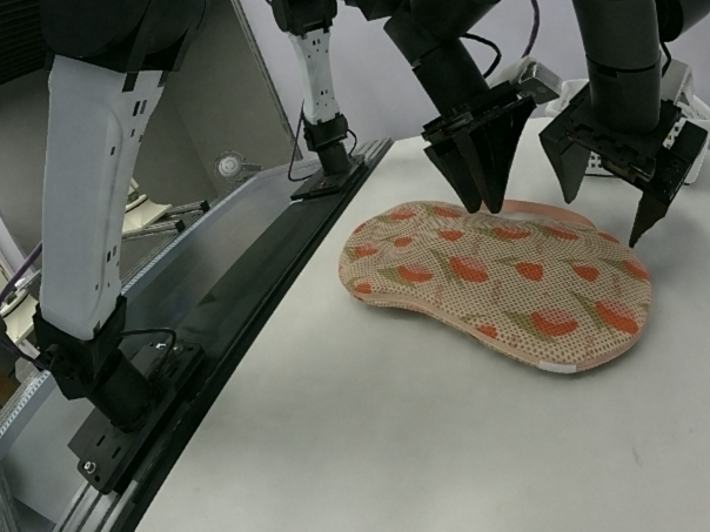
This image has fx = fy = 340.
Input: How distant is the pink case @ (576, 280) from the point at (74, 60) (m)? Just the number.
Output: 0.352
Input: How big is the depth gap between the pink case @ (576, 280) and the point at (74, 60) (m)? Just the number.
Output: 0.123
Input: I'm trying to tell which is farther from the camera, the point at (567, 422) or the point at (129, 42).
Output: point at (567, 422)
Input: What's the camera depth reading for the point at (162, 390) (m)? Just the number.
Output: 0.301
